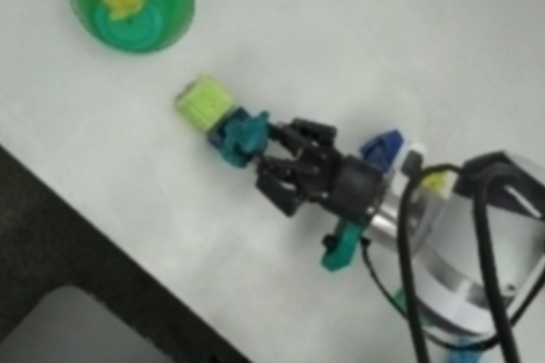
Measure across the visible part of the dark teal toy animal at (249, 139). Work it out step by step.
True size ≈ 5.2 cm
Edges: (225, 138), (267, 140)
Size in the image = √((267 - 225)² + (140 - 138)²) = 42 px
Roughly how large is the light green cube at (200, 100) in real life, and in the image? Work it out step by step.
True size ≈ 5.3 cm
Edges: (190, 90), (218, 118)
Size in the image = √((218 - 190)² + (118 - 90)²) = 40 px
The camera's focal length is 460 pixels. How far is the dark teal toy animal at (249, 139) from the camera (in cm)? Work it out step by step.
Distance = focal length × true size / size in the image = 460 × 5.2 / 42 = 57.0 cm
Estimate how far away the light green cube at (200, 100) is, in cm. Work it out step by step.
Distance = focal length × true size / size in the image = 460 × 5.3 / 40 = 61.0 cm
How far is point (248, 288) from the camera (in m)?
0.656
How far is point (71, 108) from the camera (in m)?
0.601
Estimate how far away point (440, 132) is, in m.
0.869
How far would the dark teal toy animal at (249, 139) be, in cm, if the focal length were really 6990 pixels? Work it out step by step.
Distance = focal length × true size / size in the image = 6990 × 5.2 / 42 = 865.4 cm
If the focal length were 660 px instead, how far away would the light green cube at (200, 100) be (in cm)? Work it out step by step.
Distance = focal length × true size / size in the image = 660 × 5.3 / 40 = 87.5 cm
